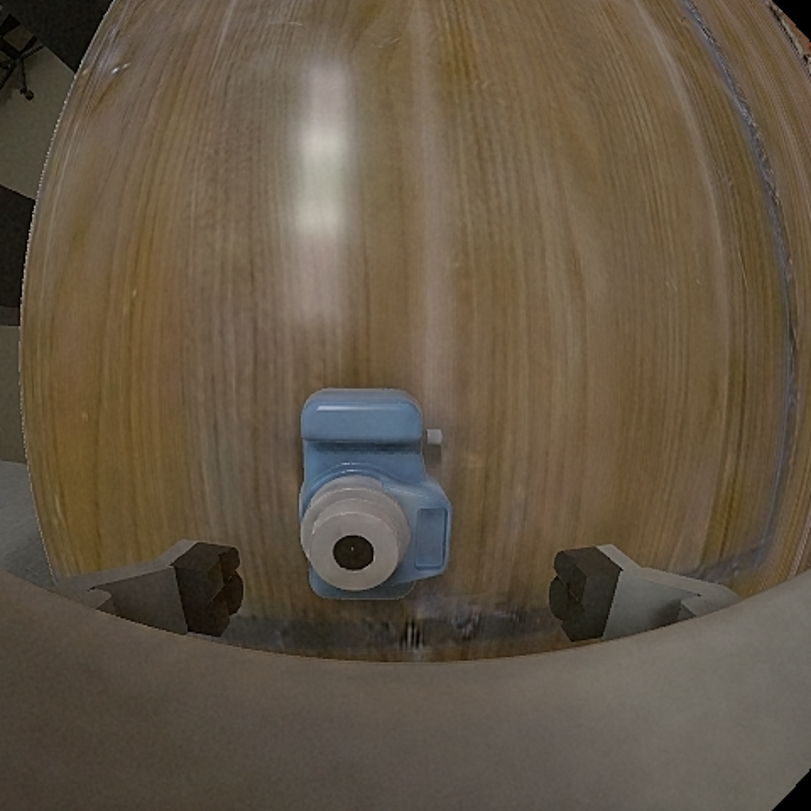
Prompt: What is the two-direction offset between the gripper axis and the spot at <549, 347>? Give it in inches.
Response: 2.6 in right, 2.5 in up

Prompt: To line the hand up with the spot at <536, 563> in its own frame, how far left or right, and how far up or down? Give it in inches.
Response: 2.7 in right, 1.5 in down

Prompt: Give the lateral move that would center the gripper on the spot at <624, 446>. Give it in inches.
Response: 4.3 in right

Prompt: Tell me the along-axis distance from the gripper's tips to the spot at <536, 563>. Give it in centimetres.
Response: 7.7 cm

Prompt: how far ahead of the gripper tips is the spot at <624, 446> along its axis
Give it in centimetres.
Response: 7.8 cm

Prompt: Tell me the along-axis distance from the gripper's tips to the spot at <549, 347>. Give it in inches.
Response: 2.9 in

